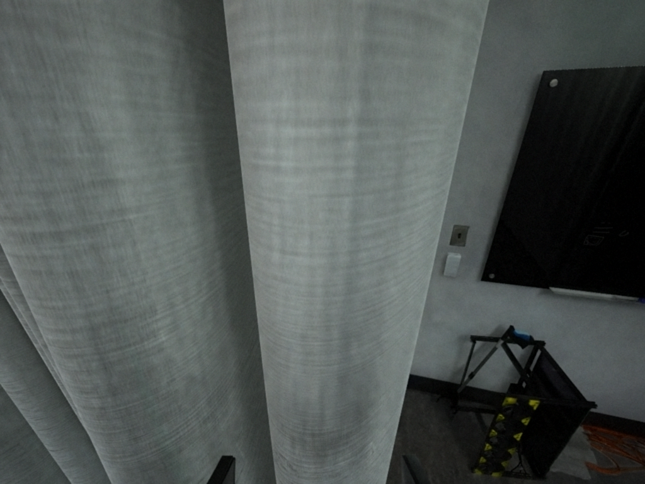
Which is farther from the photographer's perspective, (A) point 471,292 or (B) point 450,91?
(A) point 471,292

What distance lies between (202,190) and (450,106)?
0.126 m

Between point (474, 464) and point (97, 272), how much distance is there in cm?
205.4

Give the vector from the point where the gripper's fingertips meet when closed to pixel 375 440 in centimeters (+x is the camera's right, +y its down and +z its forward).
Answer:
(4.1, 2.5, 4.8)

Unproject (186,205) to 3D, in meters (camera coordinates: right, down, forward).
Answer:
(-0.068, -0.018, 0.133)

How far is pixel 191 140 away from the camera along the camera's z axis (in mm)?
131

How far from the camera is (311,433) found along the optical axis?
0.529 feet

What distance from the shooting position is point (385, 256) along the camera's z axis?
0.391 ft

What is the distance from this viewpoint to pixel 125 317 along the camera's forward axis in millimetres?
123

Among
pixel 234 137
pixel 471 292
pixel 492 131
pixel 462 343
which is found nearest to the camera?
pixel 234 137

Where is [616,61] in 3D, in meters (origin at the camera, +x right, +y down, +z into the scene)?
(0.991, -0.608, 0.900)

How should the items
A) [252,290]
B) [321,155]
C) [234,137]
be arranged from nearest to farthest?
1. [321,155]
2. [234,137]
3. [252,290]

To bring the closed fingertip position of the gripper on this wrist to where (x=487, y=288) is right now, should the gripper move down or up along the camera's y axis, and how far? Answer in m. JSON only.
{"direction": "down", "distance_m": 0.118}

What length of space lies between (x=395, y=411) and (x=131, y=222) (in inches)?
8.87

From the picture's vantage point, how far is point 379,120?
0.091 m

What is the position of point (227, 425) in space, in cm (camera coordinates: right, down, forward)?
(-7.1, 13.6, 19.9)

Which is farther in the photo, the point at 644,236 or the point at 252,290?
the point at 644,236

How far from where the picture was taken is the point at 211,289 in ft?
0.529

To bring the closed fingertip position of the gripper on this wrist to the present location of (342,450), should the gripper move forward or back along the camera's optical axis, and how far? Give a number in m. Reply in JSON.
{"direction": "forward", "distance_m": 0.025}

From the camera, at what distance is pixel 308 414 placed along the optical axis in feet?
0.504

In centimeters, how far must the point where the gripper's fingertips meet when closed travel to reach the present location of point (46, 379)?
29.9

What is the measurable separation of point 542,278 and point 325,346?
154.3 centimetres

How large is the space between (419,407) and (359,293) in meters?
2.050

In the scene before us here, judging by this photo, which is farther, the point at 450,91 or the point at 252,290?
the point at 252,290

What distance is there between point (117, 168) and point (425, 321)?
1.701 meters

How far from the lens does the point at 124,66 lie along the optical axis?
0.323ft

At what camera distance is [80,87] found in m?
0.091
